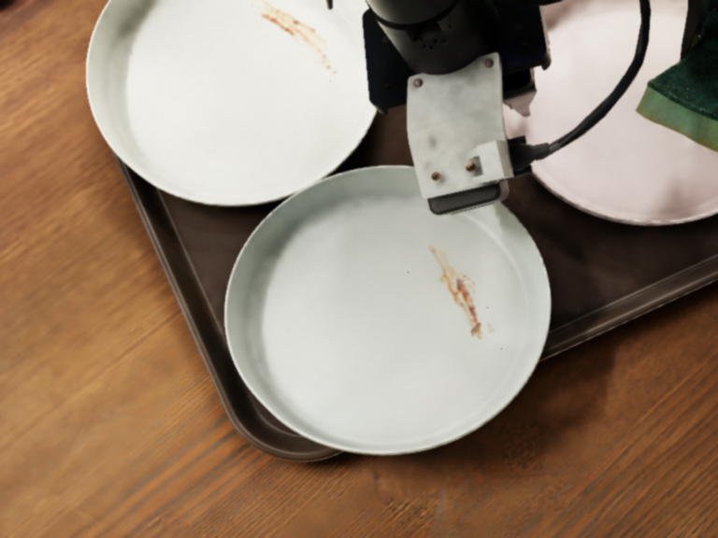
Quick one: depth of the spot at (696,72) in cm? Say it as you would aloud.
seventy-two centimetres
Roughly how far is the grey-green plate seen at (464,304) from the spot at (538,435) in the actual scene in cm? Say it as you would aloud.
nine centimetres
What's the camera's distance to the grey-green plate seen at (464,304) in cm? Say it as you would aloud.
seventy-three centimetres
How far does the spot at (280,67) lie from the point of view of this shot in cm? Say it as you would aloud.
eighty centimetres
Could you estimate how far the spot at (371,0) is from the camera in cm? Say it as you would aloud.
sixty-three centimetres
